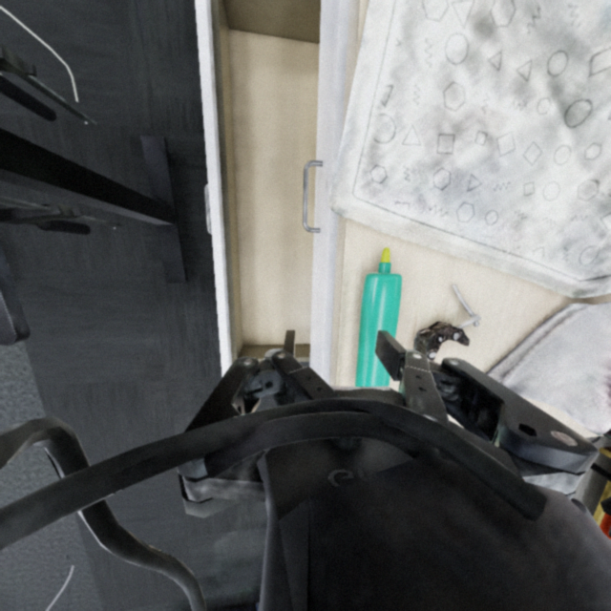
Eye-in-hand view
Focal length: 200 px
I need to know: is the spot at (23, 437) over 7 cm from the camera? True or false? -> False.
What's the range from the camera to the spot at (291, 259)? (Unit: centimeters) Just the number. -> 52.3
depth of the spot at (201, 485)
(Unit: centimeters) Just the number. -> 6.3
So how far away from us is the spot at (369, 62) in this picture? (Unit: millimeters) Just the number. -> 201
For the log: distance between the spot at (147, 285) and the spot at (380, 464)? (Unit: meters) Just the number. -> 1.266
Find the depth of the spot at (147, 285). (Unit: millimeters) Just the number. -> 1017
